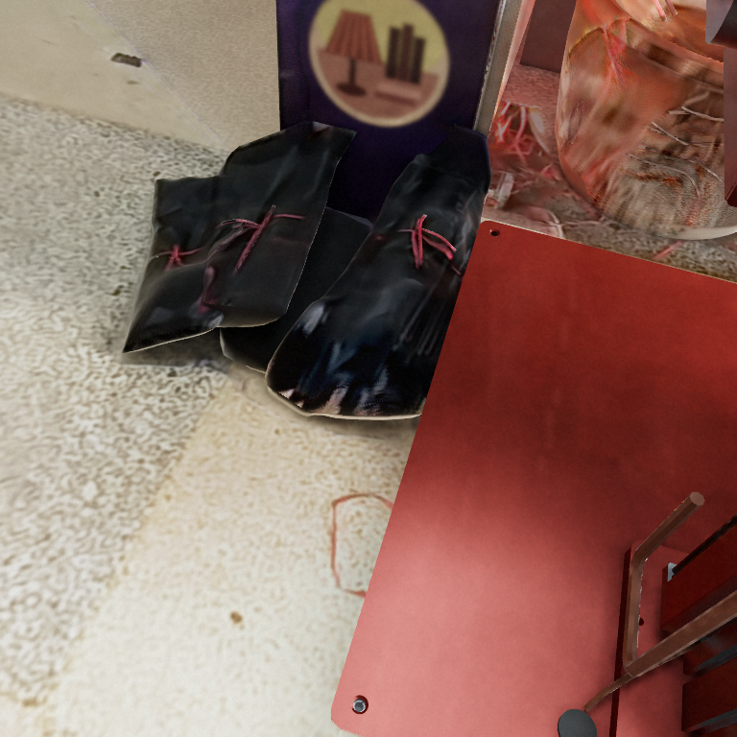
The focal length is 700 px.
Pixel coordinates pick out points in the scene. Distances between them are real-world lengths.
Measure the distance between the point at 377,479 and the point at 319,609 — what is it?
0.592ft

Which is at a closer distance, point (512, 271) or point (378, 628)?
point (378, 628)

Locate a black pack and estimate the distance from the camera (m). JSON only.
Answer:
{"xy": [185, 232], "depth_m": 1.068}

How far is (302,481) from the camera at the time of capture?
2.936 feet

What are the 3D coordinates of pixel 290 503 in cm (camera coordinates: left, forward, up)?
(9.7, 87.6, -16.8)

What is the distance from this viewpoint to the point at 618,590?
572 mm

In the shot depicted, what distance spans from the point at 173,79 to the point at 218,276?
2.235ft

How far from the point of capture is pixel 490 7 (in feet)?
2.771

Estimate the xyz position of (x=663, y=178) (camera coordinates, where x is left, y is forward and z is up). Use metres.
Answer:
(-0.458, 1.091, 0.295)

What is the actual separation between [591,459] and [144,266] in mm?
750

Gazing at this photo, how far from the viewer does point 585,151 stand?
116.9cm

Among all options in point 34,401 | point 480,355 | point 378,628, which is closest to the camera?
point 378,628

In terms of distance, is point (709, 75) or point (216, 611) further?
point (709, 75)

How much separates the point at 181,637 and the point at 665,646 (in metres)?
0.534

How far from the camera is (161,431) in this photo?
92.3 centimetres

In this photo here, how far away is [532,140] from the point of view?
135.1 cm

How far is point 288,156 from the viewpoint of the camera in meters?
1.083

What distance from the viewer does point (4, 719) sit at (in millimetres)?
715
